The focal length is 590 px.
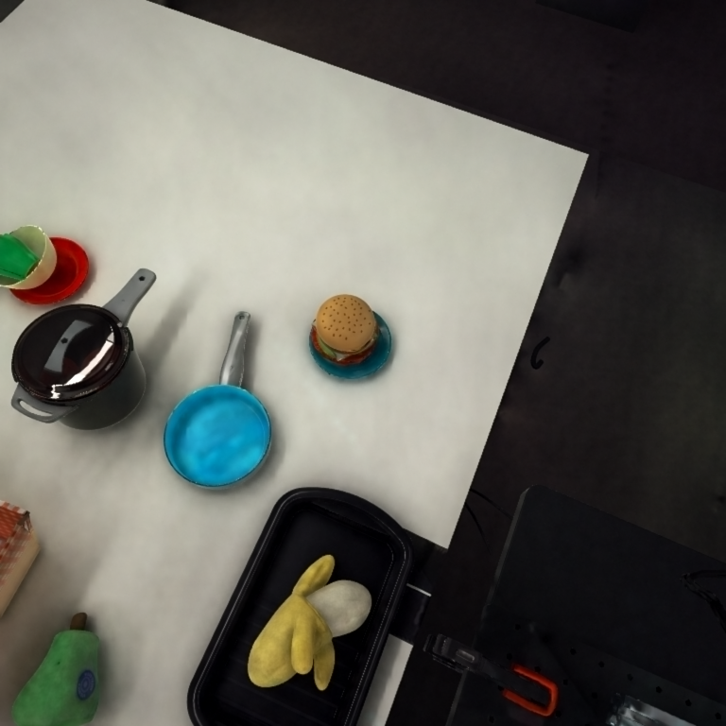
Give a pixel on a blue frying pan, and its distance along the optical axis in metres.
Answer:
(210, 422), 0.664 metres

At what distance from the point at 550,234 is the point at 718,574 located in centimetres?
47.8

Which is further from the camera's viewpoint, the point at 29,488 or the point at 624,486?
the point at 624,486

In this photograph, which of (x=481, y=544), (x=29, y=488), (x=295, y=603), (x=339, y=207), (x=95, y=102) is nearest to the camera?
(x=295, y=603)

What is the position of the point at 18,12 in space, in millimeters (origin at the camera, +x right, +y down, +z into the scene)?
(-541, -550, 922)

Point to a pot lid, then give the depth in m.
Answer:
(50, 359), 0.576 m

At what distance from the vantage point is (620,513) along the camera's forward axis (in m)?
1.412

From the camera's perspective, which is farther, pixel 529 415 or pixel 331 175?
pixel 529 415

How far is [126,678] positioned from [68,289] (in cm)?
43.9

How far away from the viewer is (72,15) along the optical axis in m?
0.925

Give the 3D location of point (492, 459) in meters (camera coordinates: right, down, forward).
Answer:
(0.321, 0.240, 1.452)

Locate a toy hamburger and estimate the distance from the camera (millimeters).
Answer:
[354,328], 651 millimeters

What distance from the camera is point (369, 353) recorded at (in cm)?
68.9

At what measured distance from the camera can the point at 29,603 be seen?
58.2cm

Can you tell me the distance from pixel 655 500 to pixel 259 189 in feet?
3.947

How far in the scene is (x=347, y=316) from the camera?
0.653 metres

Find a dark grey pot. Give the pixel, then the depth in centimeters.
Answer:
(105,405), 60.3 centimeters

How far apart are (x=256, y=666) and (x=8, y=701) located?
0.829ft

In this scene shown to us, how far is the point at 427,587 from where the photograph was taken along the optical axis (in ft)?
1.985

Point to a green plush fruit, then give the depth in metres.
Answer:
[77, 687], 0.514 metres

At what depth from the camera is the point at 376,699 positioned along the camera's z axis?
22.14 inches

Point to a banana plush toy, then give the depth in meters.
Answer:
[316, 601], 0.537 meters

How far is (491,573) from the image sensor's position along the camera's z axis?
52.89 inches
